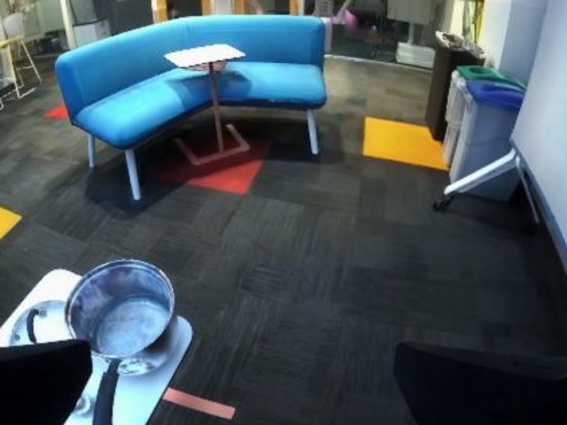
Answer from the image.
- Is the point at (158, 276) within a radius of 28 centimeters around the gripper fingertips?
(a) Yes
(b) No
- (b) No
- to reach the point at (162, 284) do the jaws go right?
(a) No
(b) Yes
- (a) No
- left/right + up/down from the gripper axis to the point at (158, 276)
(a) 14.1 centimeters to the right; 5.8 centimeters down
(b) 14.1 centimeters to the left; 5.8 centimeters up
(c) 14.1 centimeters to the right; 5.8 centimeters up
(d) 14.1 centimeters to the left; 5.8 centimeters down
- (d) 14.1 centimeters to the left; 5.8 centimeters down
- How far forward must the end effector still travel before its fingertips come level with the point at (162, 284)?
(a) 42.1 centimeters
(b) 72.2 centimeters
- (a) 42.1 centimeters
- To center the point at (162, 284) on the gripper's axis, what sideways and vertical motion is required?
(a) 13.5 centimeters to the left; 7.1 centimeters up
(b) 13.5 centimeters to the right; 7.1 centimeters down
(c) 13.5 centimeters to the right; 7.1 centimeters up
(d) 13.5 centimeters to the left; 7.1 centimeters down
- (d) 13.5 centimeters to the left; 7.1 centimeters down
